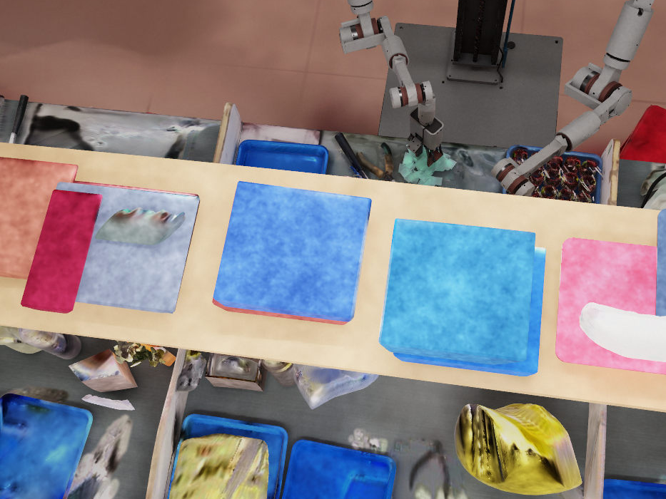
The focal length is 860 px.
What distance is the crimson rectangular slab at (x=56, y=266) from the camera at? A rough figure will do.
The camera is 1.6 metres from the crimson rectangular slab at (x=56, y=266).
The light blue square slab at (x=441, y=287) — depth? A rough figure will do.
Looks like 1.5 metres.
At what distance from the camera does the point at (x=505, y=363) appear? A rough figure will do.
About 1.5 metres.
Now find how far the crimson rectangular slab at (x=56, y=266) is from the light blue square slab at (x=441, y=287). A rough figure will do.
~0.7 metres
